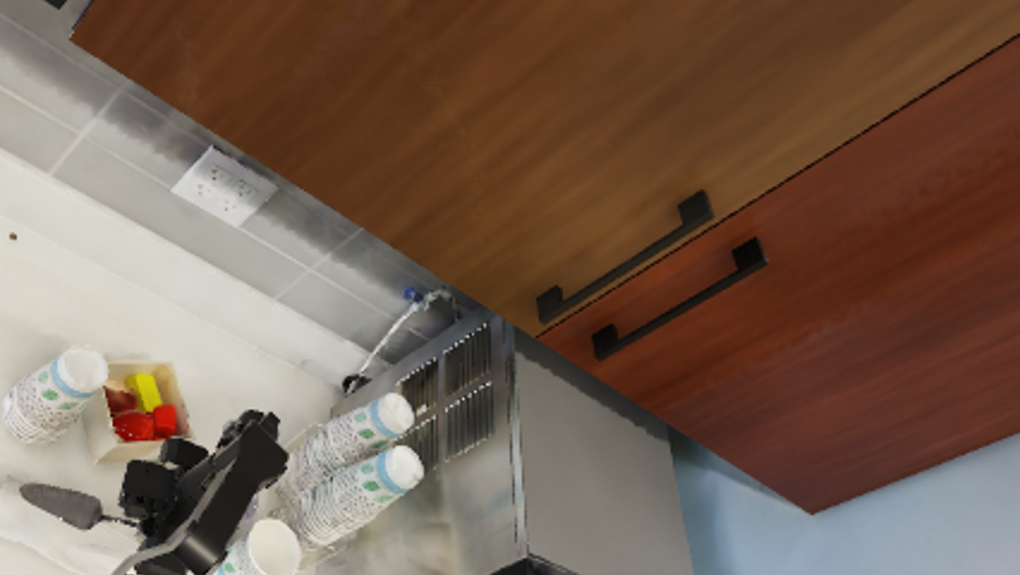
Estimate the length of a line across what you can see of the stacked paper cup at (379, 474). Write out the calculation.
Actual span ≈ 13.2 cm
Edges: (339, 507), (411, 449)
Span in pixels = √((411 - 339)² + (507 - 449)²) = 92 px
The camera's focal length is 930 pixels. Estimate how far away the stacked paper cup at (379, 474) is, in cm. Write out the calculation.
Distance = focal length · actual span / span in pixels = 930 · 13.2 / 92 = 133.4 cm
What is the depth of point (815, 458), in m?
1.296
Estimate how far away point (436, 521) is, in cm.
131.3
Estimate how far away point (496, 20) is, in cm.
77.8
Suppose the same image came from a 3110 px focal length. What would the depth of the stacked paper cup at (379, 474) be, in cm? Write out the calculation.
Distance = focal length · actual span / span in pixels = 3110 · 13.2 / 92 = 446.2 cm
